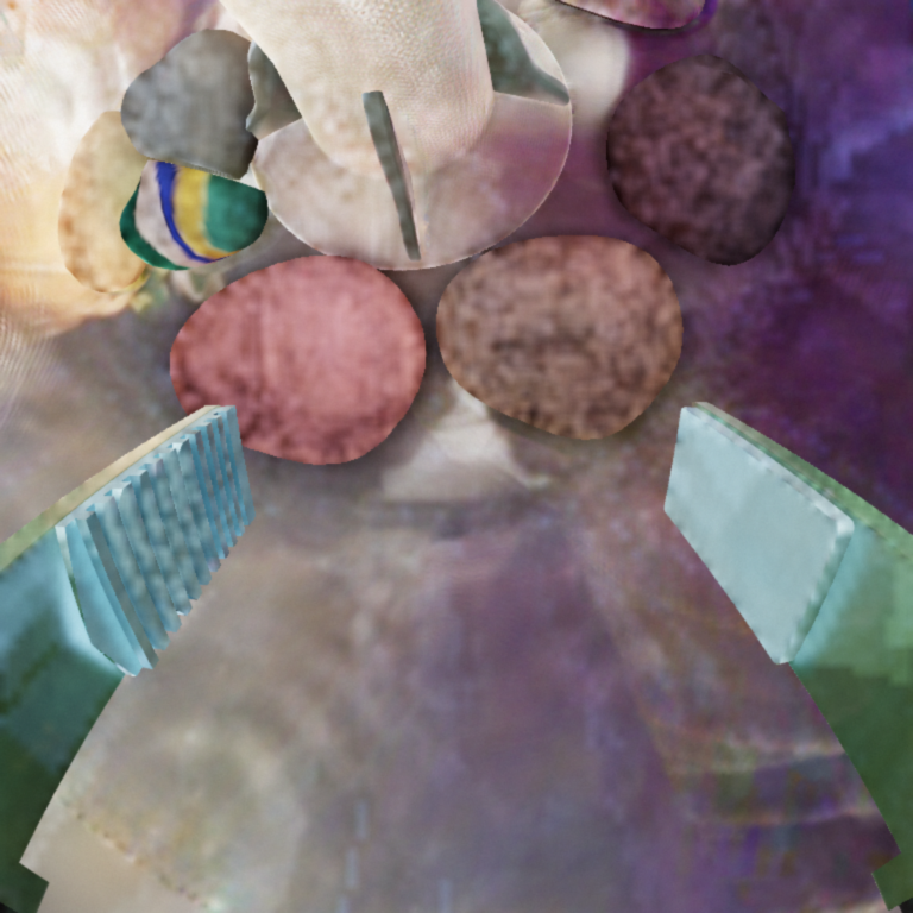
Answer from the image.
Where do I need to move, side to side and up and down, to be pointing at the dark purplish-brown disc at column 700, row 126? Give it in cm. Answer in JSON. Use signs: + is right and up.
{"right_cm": 12.0, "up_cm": 12.0}
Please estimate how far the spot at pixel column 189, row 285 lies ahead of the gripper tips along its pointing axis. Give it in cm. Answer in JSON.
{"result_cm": 20.3}
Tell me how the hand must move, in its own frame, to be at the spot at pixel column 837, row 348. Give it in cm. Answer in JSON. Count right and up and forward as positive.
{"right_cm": 20.9, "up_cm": 1.6, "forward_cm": 11.7}
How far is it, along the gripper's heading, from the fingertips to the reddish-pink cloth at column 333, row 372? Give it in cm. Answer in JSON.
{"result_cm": 16.7}
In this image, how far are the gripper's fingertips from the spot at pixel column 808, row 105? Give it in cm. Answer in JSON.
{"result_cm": 33.8}
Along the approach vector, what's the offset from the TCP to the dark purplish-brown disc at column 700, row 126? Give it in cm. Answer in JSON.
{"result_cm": 13.4}
